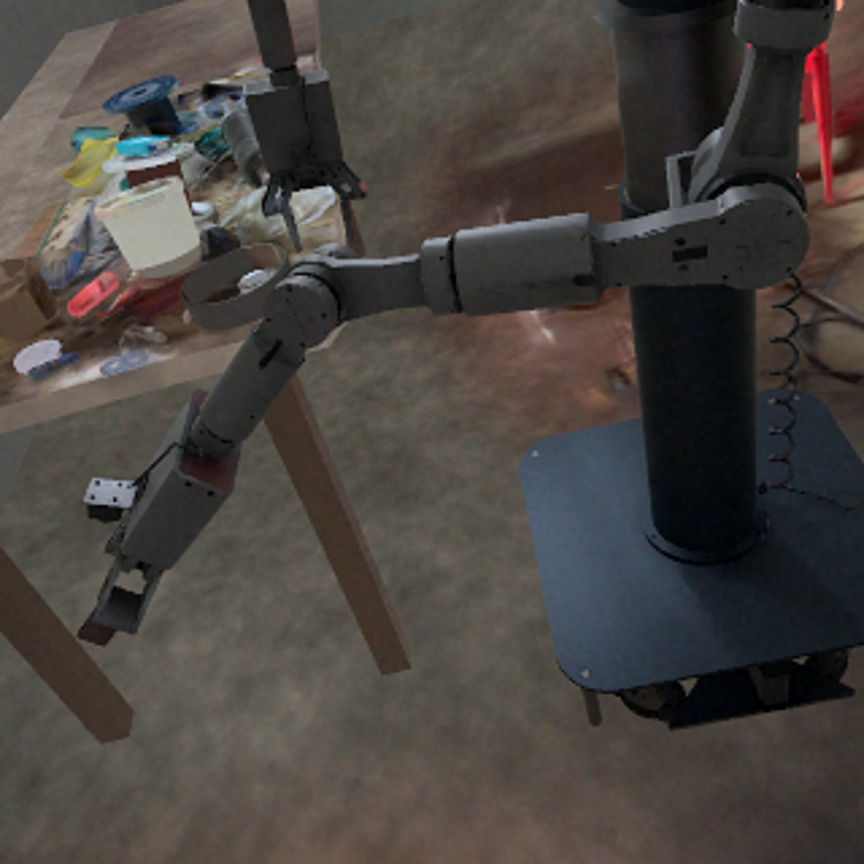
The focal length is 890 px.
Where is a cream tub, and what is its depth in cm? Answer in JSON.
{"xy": [152, 241], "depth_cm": 112.7}
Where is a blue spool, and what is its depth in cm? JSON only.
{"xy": [155, 114], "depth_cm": 149.4}
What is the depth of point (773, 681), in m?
1.214
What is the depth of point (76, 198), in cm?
140.0
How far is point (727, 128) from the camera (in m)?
0.547
